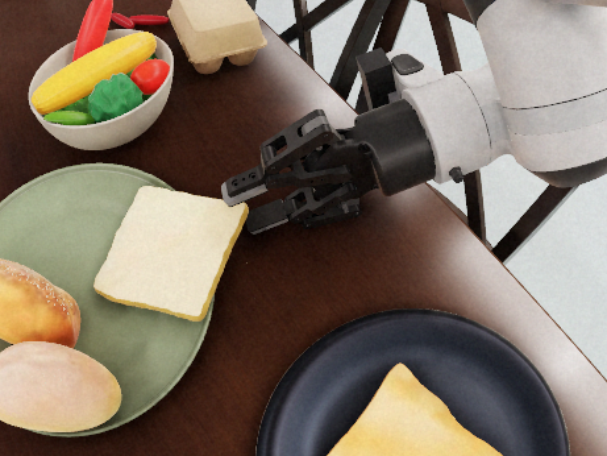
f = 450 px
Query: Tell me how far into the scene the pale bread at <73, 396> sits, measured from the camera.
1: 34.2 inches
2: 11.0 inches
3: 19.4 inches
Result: 2
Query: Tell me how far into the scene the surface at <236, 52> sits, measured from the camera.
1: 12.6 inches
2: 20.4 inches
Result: 2
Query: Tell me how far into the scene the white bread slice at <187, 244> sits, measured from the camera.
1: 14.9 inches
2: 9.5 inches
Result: 1
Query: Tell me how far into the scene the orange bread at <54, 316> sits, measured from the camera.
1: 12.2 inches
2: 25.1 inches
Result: 1
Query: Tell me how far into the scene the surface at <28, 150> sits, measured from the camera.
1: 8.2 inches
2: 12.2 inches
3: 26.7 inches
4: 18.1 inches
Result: 4
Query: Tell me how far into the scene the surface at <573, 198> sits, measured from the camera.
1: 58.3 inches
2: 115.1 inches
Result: 1
